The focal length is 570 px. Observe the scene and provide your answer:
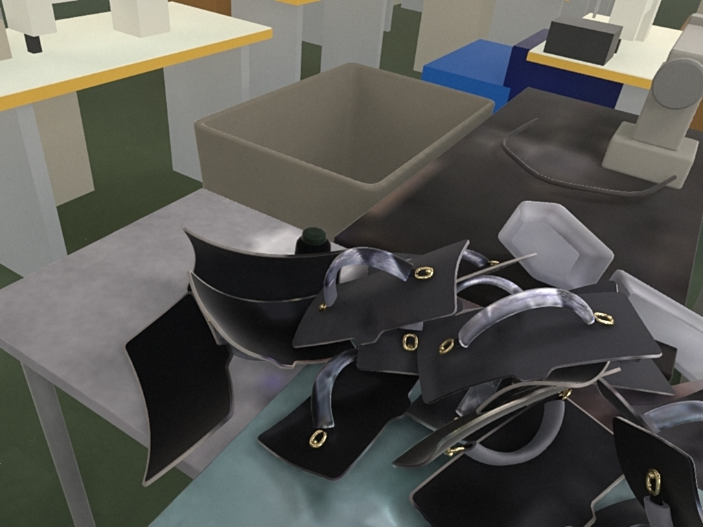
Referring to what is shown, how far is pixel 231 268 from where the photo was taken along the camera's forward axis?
0.860 m

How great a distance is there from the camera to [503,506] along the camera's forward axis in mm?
582

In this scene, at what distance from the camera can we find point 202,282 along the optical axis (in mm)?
754

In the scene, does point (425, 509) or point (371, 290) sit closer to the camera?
point (425, 509)

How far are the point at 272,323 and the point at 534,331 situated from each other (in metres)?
0.358

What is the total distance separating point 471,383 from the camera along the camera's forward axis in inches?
24.11

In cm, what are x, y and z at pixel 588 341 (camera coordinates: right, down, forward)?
(24.9, 8.2, 60.4)

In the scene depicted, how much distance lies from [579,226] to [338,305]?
1.387 ft

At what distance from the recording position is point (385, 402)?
694mm

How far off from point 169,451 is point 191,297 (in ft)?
0.721

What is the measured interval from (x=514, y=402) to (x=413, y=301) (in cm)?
17.2

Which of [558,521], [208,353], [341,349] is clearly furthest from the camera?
[341,349]

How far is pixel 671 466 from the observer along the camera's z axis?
1.616 ft

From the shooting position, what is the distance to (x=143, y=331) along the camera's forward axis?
782 mm

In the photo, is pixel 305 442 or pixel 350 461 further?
pixel 305 442

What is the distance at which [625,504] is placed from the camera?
63.9cm

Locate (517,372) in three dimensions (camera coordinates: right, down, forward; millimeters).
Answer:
(172, 113, 597)
